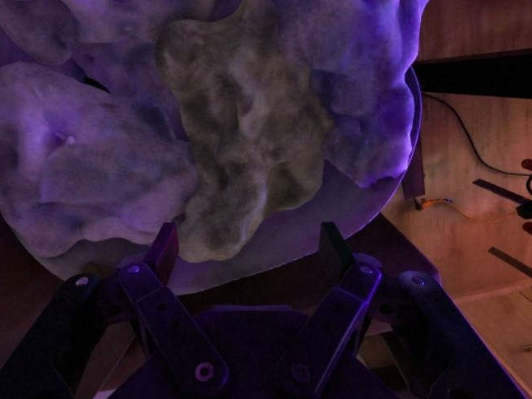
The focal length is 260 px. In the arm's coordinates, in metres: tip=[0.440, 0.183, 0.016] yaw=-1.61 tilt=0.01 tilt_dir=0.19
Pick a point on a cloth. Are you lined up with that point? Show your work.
Cloth: at (231, 97)
Going straight down, the gripper lands at: (248, 176)
Gap right in the image ≈ -0.017 m
Gap up in the image ≈ 0.073 m
Image right, in the arm's axes = (cos(yaw), sin(yaw)) = (cos(-1.61), sin(-1.61)) = (-0.039, -0.999)
Image up, in the arm's axes = (-sin(yaw), cos(yaw)) = (0.999, -0.039)
Move = gap right * image right + gap up * image up = -0.017 * (-0.039, -0.999) + 0.073 * (0.999, -0.039) = (0.074, 0.014) m
Target = tip + move = (0.440, 0.183) + (0.074, 0.014) = (0.514, 0.197) m
Length of the move = sqrt(0.074^2 + 0.014^2) = 0.075 m
Lined up (within 0.02 m)? 0.075 >= 0.02, so no
